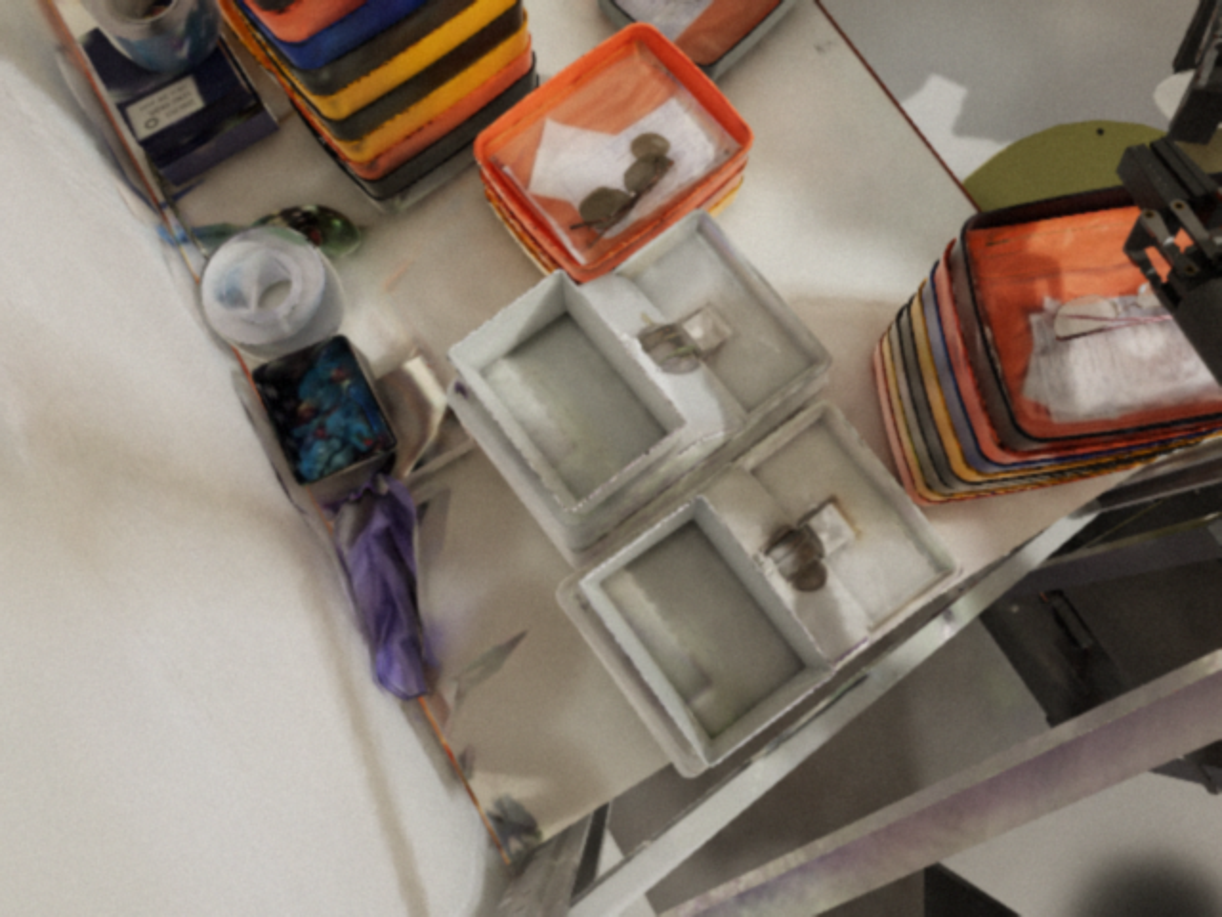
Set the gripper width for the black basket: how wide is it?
About 107 millimetres
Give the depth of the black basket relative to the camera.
About 914 millimetres
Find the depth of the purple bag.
About 878 millimetres
